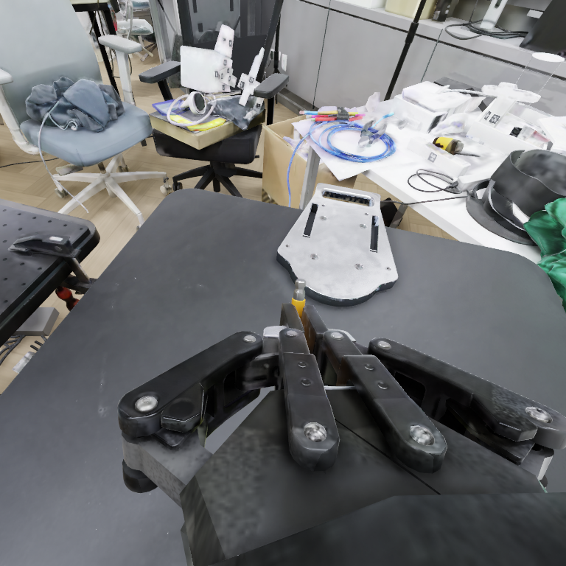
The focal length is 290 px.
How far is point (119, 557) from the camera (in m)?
0.248
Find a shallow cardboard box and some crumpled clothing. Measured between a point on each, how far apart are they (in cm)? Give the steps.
Shallow cardboard box: at (228, 116), depth ≈ 128.7 cm
Crumpled clothing: at (47, 103), depth ≈ 123.3 cm
Difference across the image ≈ 77.5 cm
Depth difference = 128.7 - 123.3 = 5.4 cm
Total distance = √(difference across the image² + depth difference²) = √(77.5² + 5.4²) = 77.7 cm
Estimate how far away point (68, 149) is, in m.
1.176
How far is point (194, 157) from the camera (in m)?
1.390
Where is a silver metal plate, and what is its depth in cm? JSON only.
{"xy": [324, 269], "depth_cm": 43.6}
